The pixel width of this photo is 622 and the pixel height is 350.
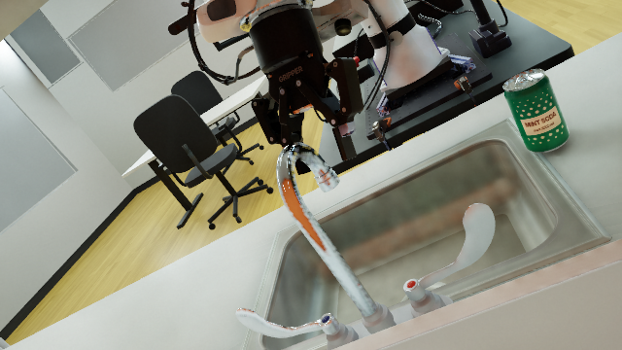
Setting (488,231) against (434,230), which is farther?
(434,230)

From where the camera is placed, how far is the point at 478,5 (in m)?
1.12

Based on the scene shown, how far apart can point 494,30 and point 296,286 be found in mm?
771

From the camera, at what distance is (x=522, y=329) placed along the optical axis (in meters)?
0.35

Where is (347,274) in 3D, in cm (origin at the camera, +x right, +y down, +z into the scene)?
(3.6, 9.7, 46.4)

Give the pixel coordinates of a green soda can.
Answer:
(537,111)

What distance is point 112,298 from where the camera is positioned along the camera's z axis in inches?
46.49

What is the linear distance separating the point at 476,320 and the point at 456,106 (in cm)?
73.1

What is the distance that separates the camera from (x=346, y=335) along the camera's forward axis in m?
0.51

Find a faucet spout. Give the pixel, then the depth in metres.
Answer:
(287, 179), 0.439 metres

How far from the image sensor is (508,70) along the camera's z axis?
100.5cm

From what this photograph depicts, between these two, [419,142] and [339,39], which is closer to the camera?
[419,142]

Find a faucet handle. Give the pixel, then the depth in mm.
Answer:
(484, 226), 455 mm

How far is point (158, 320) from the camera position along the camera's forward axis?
91.7cm

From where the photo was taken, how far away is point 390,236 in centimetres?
87.0

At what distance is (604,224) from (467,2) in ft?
4.45

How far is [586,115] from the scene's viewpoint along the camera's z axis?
0.67m

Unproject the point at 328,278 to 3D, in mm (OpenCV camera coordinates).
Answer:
(32, 196, 897)

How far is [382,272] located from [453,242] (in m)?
0.13

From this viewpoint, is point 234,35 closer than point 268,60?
No
